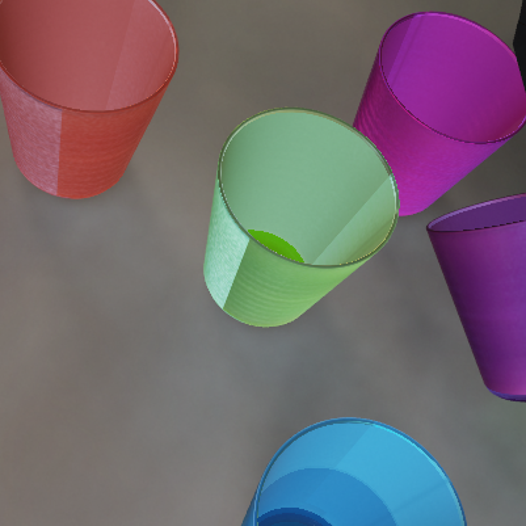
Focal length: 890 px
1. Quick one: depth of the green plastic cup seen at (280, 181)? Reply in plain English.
It's roughly 15.9 inches from the lens.
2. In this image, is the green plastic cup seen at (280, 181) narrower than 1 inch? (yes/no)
no
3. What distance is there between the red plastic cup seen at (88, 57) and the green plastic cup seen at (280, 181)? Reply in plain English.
The distance is about 4.2 inches.
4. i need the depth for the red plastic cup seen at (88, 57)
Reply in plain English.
Estimated at 16.1 inches.
